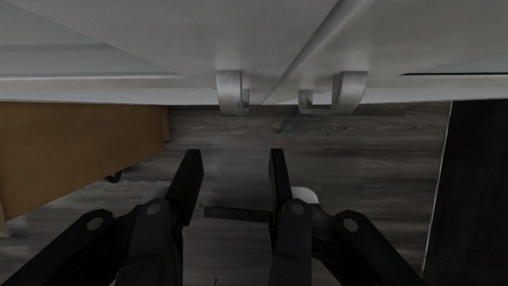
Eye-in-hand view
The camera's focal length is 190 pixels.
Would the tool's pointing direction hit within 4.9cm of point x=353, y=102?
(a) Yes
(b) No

(b)

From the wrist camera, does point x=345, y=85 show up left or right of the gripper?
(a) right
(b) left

(a)

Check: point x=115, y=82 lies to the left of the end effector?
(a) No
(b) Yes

(b)

